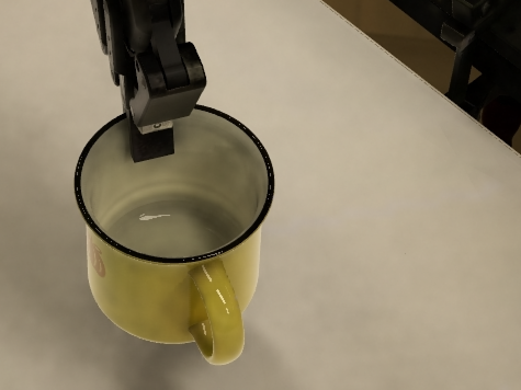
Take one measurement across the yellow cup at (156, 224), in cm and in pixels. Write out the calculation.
Actual size ≈ 9.2 cm
Edge pixels: (79, 210), (259, 244)
Apparent size = sqrt((259 - 79)^2 + (244 - 210)^2) = 183 px
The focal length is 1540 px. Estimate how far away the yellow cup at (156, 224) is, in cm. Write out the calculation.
Distance = focal length * actual size / apparent size = 1540 * 9.2 / 183 = 77.4 cm
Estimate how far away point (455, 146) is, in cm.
93.6
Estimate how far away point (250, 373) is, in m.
0.83
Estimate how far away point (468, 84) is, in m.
1.01
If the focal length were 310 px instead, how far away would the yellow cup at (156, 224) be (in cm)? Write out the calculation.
Distance = focal length * actual size / apparent size = 310 * 9.2 / 183 = 15.6 cm
